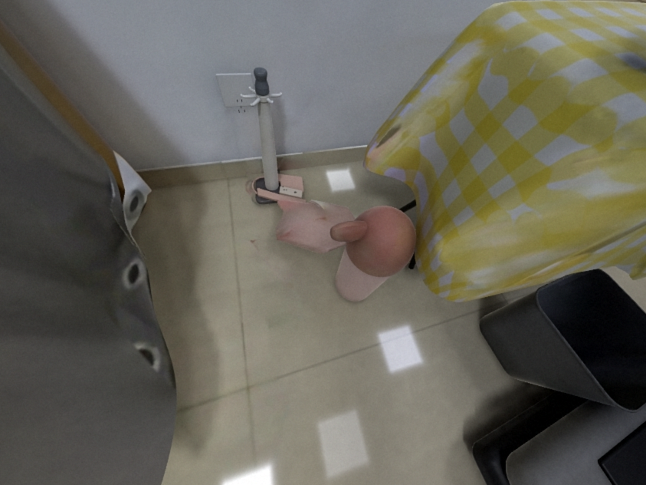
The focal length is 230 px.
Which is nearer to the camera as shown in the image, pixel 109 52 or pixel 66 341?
pixel 66 341

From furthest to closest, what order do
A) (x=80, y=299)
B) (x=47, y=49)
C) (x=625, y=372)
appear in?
1. (x=625, y=372)
2. (x=47, y=49)
3. (x=80, y=299)

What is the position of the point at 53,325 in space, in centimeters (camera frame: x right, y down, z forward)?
(-38.7, 11.5, 35.8)

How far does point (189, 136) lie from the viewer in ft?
2.284

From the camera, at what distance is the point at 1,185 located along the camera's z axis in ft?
1.101

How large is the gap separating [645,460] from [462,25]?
1030 millimetres

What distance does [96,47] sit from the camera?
473 millimetres

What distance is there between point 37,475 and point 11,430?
0.189 ft

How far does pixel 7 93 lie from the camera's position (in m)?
0.372

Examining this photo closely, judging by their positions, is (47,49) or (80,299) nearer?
(80,299)

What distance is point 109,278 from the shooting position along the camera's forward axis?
1.473ft

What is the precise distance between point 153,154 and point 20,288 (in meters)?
0.524

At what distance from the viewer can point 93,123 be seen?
60.3 cm

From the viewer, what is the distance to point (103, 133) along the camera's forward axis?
63.0cm

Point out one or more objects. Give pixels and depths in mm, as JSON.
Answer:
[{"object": "dark grey bin", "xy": [606, 326], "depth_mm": 542}, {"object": "pink rounded cylinder", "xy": [391, 249], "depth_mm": 400}, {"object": "light grey pole stand", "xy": [265, 194], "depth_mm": 800}]

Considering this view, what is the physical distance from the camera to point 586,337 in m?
0.583

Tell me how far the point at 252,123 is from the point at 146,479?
796mm

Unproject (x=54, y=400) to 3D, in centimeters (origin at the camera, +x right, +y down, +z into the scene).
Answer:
(-34.9, 20.2, 33.1)
